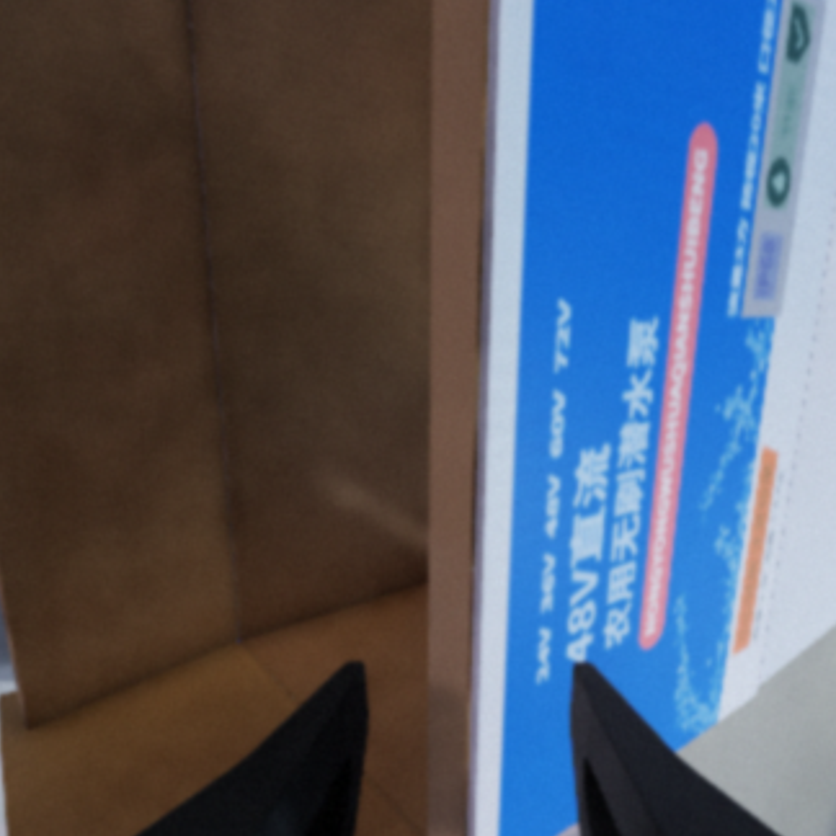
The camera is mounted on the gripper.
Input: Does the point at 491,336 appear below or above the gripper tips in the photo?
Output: above
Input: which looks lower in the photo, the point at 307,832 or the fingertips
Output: the point at 307,832
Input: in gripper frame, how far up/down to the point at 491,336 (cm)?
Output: 4.6 cm up
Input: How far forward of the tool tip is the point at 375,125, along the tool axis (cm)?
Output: about 31.9 cm
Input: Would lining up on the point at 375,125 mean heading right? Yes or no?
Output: no
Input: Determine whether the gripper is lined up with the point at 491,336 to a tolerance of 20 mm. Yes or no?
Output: no
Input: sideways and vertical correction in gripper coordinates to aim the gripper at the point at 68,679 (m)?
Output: 0.188 m to the left and 0.129 m down
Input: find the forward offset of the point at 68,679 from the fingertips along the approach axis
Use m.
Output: about 0.144 m
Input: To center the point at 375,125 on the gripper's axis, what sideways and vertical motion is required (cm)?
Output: 5.8 cm to the left and 10.9 cm up
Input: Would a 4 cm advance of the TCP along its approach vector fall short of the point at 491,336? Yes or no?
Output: yes
